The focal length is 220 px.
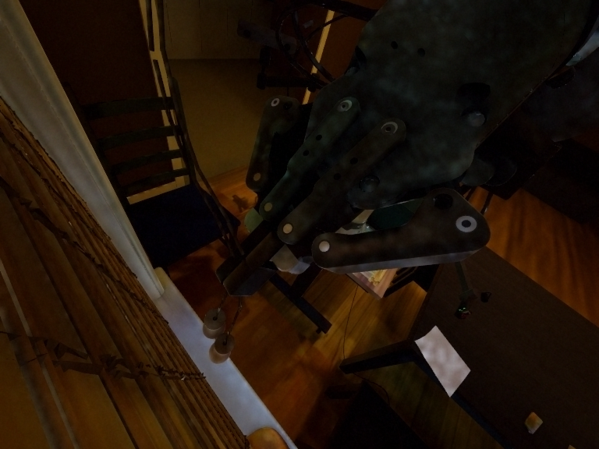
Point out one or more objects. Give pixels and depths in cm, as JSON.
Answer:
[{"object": "blind pull cords", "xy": [217, 354], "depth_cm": 18.0}, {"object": "napkin", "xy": [446, 363], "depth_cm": 84.9}]

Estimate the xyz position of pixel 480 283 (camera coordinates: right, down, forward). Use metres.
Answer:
(0.967, 0.315, 1.174)

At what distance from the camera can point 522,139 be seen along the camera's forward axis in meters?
0.126

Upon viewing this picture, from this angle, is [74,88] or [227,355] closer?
[227,355]

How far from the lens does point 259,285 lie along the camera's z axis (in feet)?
0.382

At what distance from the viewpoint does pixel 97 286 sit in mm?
70

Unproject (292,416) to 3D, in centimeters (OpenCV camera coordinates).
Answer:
(-4.1, 105.5, 120.3)

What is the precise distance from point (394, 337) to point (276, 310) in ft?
2.990

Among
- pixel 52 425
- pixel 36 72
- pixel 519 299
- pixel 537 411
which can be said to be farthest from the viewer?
pixel 519 299

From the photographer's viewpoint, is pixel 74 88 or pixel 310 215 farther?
pixel 74 88

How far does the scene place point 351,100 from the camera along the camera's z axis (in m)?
0.099

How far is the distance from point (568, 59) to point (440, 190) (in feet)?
0.262

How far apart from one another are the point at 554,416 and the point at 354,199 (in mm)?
1428

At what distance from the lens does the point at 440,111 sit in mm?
87

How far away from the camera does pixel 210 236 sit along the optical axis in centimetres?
121.0

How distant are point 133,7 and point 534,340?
2438 millimetres

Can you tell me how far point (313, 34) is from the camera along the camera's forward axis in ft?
1.628

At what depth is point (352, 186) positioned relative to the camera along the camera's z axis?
90 millimetres
